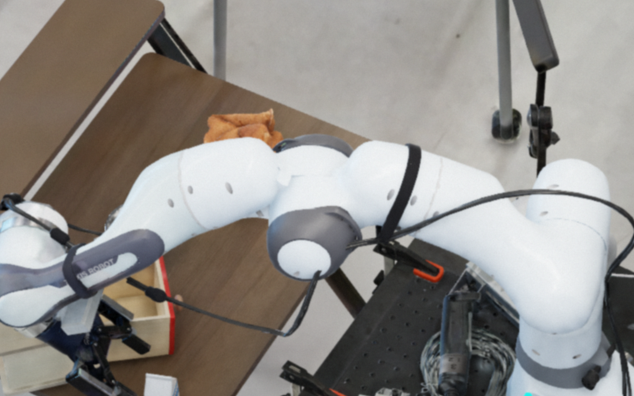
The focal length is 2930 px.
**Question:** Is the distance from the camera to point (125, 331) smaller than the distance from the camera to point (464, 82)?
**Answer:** Yes

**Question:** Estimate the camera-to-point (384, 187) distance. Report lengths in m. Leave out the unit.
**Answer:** 3.70

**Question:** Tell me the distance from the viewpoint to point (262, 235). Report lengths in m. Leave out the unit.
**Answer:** 4.34

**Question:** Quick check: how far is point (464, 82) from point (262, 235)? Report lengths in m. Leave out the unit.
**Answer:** 1.19

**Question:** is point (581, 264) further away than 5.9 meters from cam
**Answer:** No

